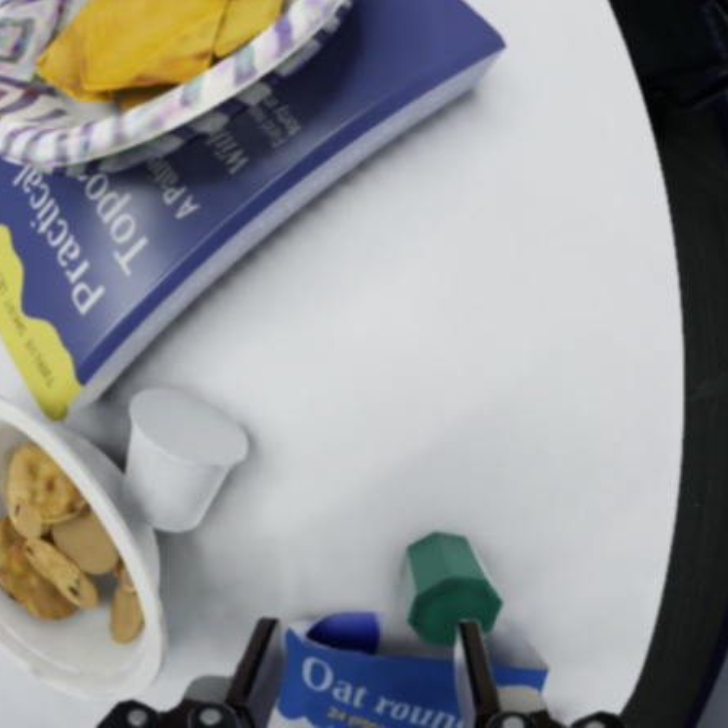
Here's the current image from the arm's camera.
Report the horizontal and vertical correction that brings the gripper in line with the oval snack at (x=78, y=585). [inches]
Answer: left 6.0, then down 1.3
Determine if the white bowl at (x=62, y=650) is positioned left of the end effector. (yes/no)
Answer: Yes
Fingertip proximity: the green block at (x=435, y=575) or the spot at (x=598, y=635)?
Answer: green block at (x=435, y=575)
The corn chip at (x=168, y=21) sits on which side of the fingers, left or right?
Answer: left
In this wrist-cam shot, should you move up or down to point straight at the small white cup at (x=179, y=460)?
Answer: up
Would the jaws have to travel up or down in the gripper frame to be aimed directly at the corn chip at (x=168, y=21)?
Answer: up
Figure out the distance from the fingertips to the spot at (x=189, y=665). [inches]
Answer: 6.3
